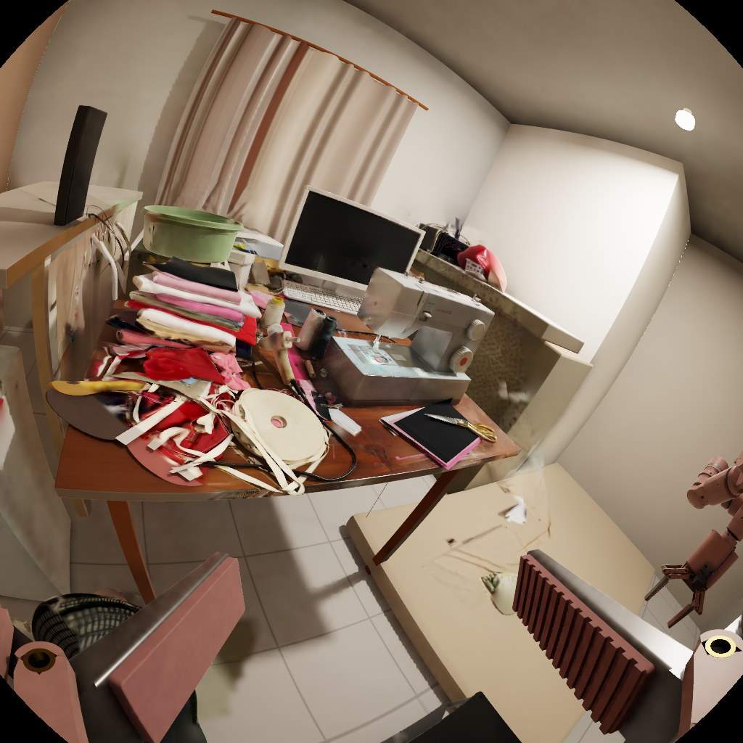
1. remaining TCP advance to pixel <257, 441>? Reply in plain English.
That'd be 40.3 centimeters.
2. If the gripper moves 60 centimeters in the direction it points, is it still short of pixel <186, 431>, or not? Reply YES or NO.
NO
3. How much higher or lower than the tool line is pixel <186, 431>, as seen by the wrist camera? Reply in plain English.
0.8 centimeters up in the tool frame.
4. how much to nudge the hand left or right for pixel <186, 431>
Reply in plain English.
27.4 centimeters to the left.
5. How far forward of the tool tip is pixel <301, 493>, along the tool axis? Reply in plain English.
About 38.8 centimeters.
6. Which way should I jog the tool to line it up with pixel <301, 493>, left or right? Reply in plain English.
Going by the photo, left.
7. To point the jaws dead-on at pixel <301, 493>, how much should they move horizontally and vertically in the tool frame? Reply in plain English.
Move the gripper 10.8 centimeters to the left and 8.5 centimeters down.
